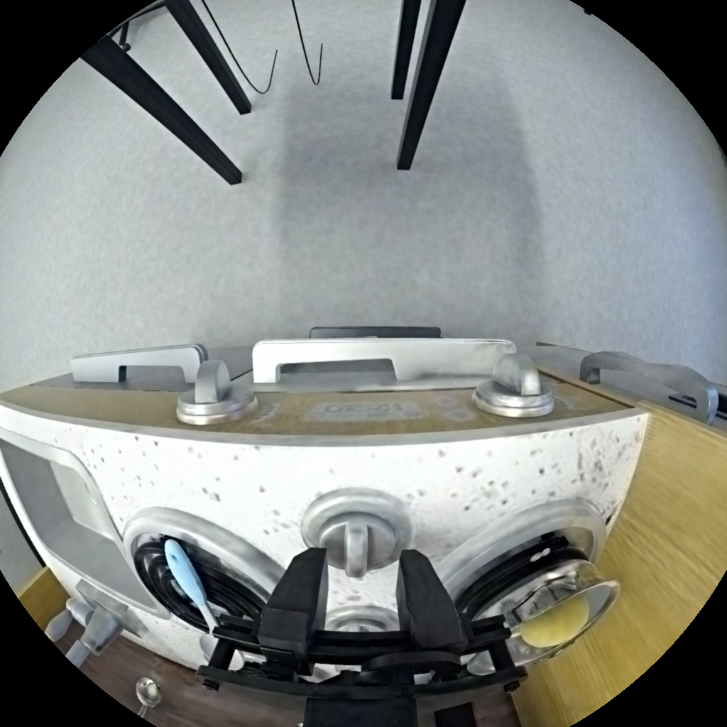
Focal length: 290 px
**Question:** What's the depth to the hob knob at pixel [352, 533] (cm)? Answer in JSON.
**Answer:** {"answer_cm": 10.2}

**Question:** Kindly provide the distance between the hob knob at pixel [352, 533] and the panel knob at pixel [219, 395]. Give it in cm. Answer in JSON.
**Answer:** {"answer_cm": 10.4}

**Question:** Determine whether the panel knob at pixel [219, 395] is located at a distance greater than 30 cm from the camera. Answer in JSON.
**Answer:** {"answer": false}

